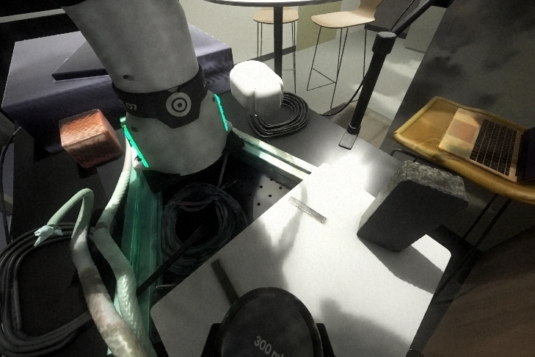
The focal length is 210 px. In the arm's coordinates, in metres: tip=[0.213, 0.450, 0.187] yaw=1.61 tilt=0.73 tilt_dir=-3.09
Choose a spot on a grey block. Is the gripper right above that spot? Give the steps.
Grey block: at (409, 213)
Where the gripper would land: (269, 340)
Gap right in the image ≈ 0.137 m
Gap up in the image ≈ 0.090 m
Image right, in the arm's axes = (cos(yaw), sin(yaw)) = (cos(1.61), sin(1.61)) = (-0.039, 0.999)
Image up, in the arm's axes = (-sin(yaw), cos(yaw)) = (-0.999, -0.039)
Move = gap right * image right + gap up * image up = 0.137 * (-0.039, 0.999) + 0.090 * (-0.999, -0.039) = (-0.095, 0.133) m
New position = tip + move = (0.213, 0.450) + (-0.095, 0.133) = (0.118, 0.583) m
Distance to move = sqrt((-0.095)^2 + 0.133^2) = 0.163 m
Lined up (within 0.02 m)? 0.163 >= 0.02, so no
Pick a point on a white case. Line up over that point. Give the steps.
White case: at (252, 93)
Where the gripper would land: (269, 340)
Gap right in the image ≈ -0.039 m
Gap up in the image ≈ 0.414 m
Image right, in the arm's axes = (cos(yaw), sin(yaw)) = (cos(1.61), sin(1.61)) = (-0.039, 0.999)
Image up, in the arm's axes = (-sin(yaw), cos(yaw)) = (-0.999, -0.039)
Move = gap right * image right + gap up * image up = -0.039 * (-0.039, 0.999) + 0.414 * (-0.999, -0.039) = (-0.412, -0.055) m
New position = tip + move = (0.213, 0.450) + (-0.412, -0.055) = (-0.199, 0.395) m
Distance to move = sqrt((-0.412)^2 + (-0.055)^2) = 0.416 m
Lined up already (within 0.02 m)? 0.416 >= 0.02, so no
